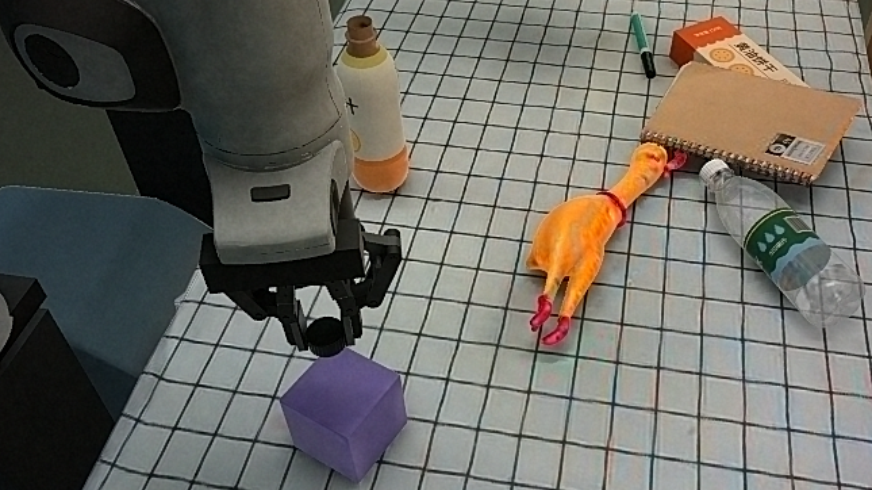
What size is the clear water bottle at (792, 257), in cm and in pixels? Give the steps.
Real span ≈ 20.7 cm
Endpoints: (711, 176), (850, 315)
Span in the image = √((850 - 711)² + (315 - 176)²) = 197 px
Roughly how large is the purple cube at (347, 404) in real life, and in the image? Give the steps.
Real span ≈ 10.2 cm
Endpoints: (308, 454), (380, 364)
Span in the image = √((380 - 308)² + (454 - 364)²) = 115 px
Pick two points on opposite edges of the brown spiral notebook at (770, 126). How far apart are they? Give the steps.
Real span ≈ 20.3 cm
Endpoints: (662, 97), (837, 144)
Span in the image = √((837 - 662)² + (144 - 97)²) = 181 px
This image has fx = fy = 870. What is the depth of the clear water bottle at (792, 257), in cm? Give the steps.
Depth = focal length × real span / span in the image = 870 × 20.7 / 197 = 91.4 cm
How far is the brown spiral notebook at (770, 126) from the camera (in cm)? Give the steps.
Depth = focal length × real span / span in the image = 870 × 20.3 / 181 = 97.6 cm
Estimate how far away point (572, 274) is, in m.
0.850
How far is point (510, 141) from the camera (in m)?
1.049
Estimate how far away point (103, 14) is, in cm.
43.3
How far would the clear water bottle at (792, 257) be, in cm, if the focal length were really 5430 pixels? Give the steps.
Depth = focal length × real span / span in the image = 5430 × 20.7 / 197 = 570.6 cm
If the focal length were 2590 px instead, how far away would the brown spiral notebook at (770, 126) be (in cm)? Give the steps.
Depth = focal length × real span / span in the image = 2590 × 20.3 / 181 = 290.5 cm
